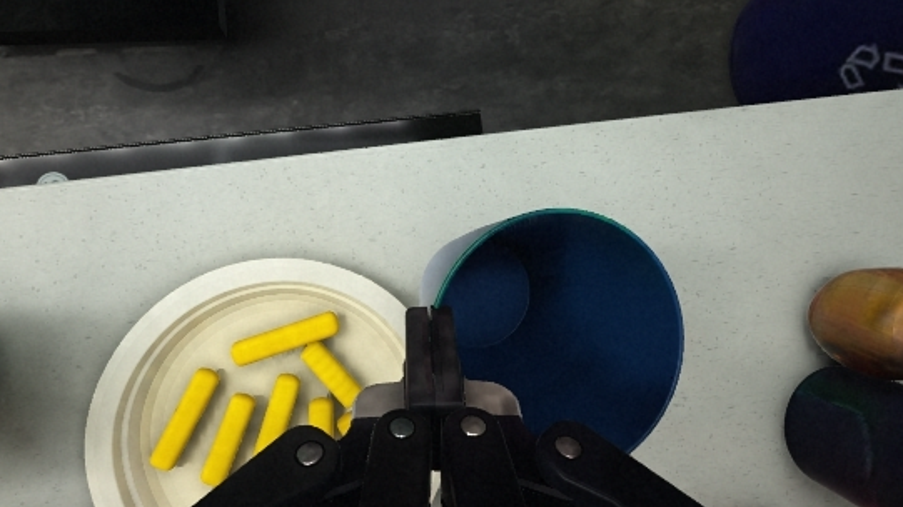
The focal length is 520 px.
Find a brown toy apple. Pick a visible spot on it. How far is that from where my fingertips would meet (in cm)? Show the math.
Where the fingertips would meet: at (430, 333), depth ≈ 15.1 cm
Brown toy apple: at (895, 342), depth ≈ 27.3 cm
Forward = object depth - fingertip depth = 27.3 - 15.1 = 12.2 cm
Right of the fingertips ≈ 24.9 cm
Down from the fingertips ≈ 3.8 cm
Total distance = √(forward² + right² + down²) = √(12.2² + 24.9² + 3.8²) = 28.0 cm
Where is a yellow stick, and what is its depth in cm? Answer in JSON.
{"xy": [332, 379], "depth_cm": 26.6}
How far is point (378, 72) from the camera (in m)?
1.169
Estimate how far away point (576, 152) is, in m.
0.302
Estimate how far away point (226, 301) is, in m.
0.262
